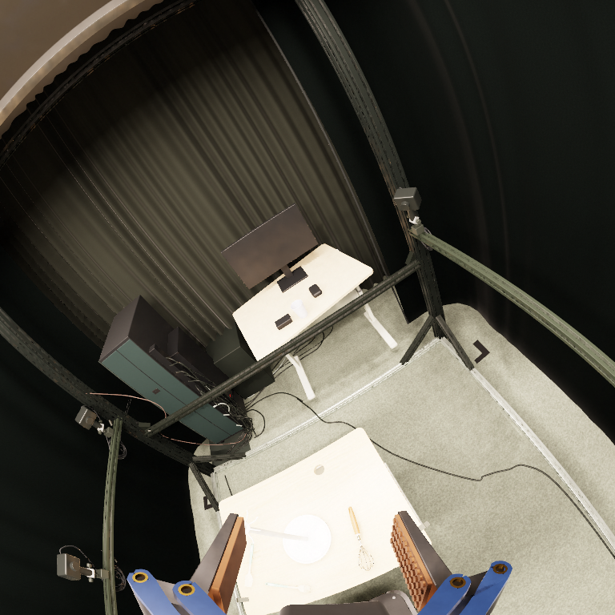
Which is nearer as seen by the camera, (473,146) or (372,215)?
(473,146)

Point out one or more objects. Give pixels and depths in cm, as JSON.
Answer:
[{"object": "white stand", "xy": [299, 544], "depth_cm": 93.0}]

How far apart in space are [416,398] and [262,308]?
1.145 m

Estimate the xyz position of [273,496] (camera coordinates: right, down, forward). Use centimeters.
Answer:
(-14.8, 82.2, 114.3)

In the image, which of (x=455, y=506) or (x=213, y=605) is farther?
(x=455, y=506)

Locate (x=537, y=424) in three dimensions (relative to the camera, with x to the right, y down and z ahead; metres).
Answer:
(1.279, 0.652, 1.257)

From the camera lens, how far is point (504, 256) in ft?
4.325

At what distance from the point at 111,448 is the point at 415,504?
1.685 m

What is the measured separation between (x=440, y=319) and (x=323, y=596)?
162.7cm

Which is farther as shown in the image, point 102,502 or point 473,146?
point 102,502

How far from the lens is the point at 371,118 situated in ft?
3.508

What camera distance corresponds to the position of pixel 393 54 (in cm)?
102.7

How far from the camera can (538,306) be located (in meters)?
0.794

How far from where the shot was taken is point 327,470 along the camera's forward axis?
3.720 ft

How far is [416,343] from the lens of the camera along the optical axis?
188.1 cm

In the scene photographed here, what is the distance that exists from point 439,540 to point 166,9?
2.565 m

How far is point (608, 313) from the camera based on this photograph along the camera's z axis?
0.765 m

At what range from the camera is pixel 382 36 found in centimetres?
97.5
